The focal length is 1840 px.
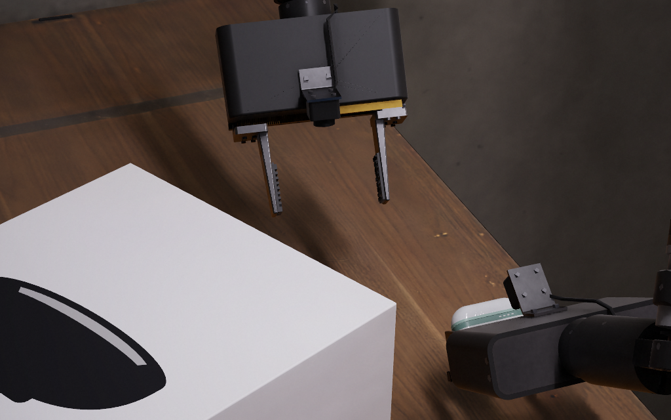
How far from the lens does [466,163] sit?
230.4 centimetres

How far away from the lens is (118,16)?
1.992 metres

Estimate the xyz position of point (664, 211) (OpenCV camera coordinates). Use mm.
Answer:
(443, 2, 2476)

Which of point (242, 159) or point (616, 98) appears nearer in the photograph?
point (242, 159)

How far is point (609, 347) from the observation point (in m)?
1.196

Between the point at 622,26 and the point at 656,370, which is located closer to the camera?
the point at 656,370

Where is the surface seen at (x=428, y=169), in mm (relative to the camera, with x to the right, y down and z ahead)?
(88, -38, 1730)

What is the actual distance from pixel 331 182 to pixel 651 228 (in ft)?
2.907

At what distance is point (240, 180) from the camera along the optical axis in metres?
1.704

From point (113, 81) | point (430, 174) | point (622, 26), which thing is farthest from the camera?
point (622, 26)

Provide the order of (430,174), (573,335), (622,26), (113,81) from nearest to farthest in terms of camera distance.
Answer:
(573,335) → (430,174) → (113,81) → (622,26)

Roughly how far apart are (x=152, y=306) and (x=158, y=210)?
11.7 cm

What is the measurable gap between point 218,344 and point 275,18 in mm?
902

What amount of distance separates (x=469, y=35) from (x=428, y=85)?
0.255 feet

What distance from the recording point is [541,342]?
126.2 centimetres

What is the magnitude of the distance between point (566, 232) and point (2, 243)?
1300 millimetres

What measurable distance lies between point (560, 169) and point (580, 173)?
0.109ft

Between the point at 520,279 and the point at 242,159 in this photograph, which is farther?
the point at 242,159

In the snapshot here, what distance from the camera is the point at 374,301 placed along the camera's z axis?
1189mm

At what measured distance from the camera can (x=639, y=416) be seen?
4.656 feet

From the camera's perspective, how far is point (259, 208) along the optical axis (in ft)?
5.457

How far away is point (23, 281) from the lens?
119.9 cm

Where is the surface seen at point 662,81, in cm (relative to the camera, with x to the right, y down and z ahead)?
(42.1, -16.5, 236.7)
